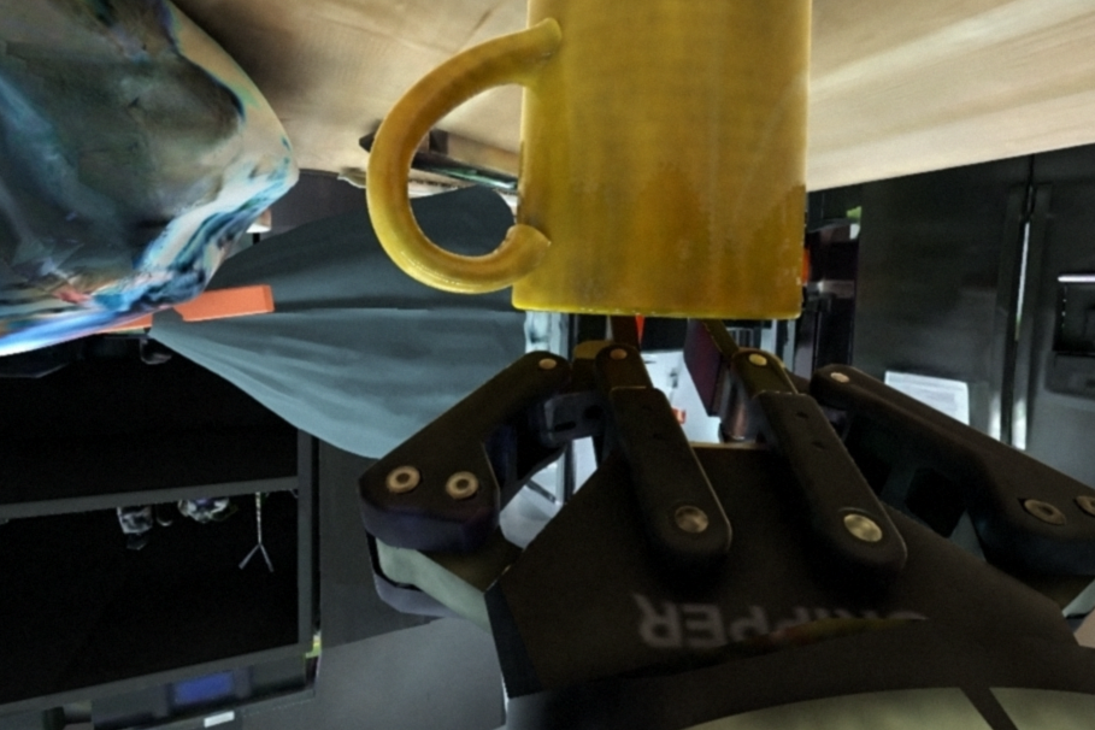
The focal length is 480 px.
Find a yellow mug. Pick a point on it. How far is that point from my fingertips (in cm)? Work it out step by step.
Where the fingertips would meet: pixel (656, 327), depth ≈ 17.0 cm
Yellow mug: pixel (634, 199), depth ≈ 11.0 cm
Ahead = object depth - fingertip depth = 11.0 - 17.0 = -6.0 cm
Right of the fingertips ≈ -1.6 cm
Down from the fingertips ≈ -3.0 cm
Straight-line distance = √(ahead² + right² + down²) = √((-6.0)² + (-1.6)² + (-3.0)²) = 6.9 cm
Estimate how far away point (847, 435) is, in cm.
12.7
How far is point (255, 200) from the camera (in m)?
0.19
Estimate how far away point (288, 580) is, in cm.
122.4
